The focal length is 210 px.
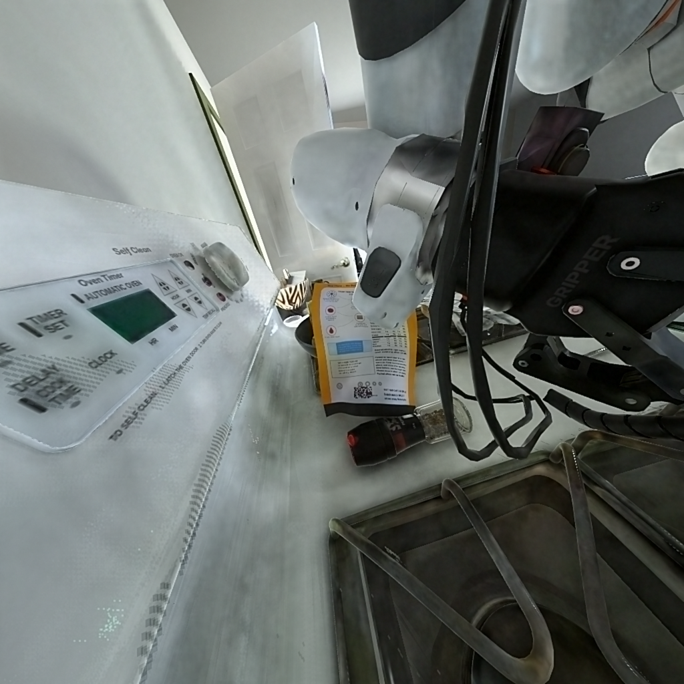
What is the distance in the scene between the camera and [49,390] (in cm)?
7.0

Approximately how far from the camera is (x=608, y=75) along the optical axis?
28.6 centimetres

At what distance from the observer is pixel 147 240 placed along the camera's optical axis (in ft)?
0.517

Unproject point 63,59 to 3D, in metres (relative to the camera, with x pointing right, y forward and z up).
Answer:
(-0.528, 0.399, 0.536)

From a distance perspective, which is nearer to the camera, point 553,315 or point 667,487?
point 553,315

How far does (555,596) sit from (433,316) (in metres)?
0.234

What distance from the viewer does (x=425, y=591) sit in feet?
0.392

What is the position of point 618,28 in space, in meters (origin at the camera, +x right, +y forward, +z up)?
(0.258, 0.196, 0.293)

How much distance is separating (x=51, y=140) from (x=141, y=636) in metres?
0.628

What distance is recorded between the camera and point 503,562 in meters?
0.123

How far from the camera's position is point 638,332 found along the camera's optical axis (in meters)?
0.102

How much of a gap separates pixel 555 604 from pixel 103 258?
348 millimetres

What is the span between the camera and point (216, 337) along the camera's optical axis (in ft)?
0.552

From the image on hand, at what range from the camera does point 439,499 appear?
18.7 cm

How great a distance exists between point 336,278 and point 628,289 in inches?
66.16

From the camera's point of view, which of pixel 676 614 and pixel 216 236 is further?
pixel 216 236

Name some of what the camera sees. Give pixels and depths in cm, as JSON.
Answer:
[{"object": "oven knob", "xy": [229, 260], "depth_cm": 22.6}, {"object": "grate", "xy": [540, 664], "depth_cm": 9.5}, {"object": "grinder", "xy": [381, 435], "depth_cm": 20.5}]

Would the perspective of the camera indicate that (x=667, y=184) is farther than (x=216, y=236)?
No
